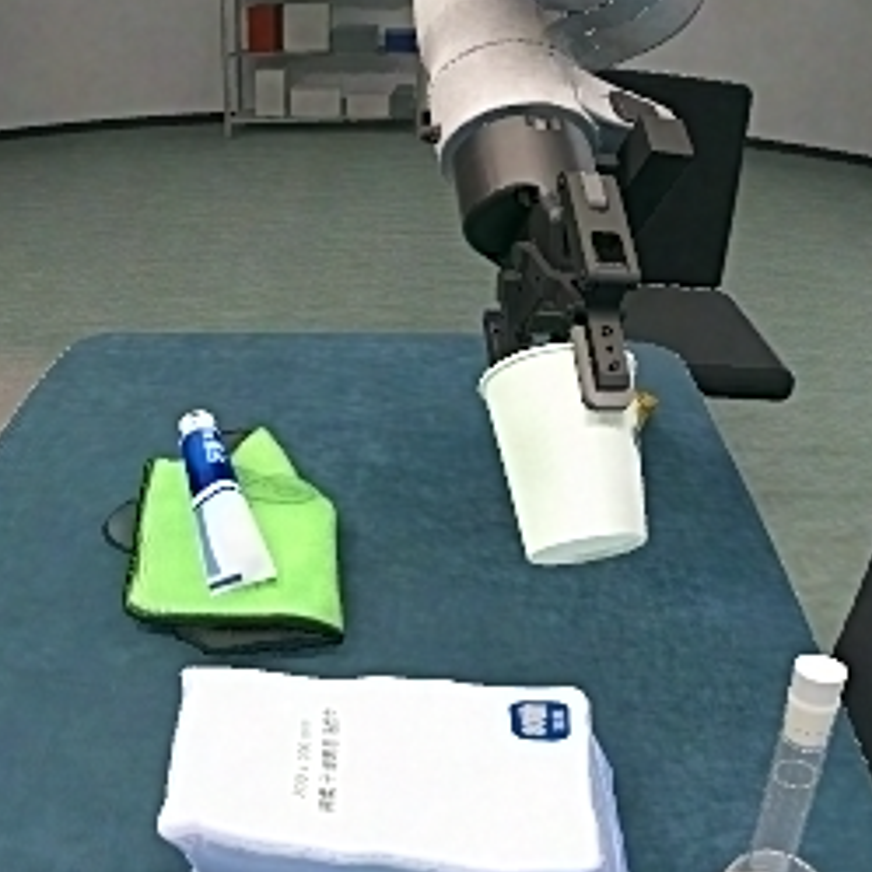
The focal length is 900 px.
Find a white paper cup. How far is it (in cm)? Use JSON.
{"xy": [537, 428], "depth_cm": 38.0}
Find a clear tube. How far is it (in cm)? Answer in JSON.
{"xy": [807, 758], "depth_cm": 30.9}
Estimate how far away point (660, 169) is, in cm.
43.0
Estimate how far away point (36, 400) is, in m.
0.877
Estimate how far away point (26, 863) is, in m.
0.454
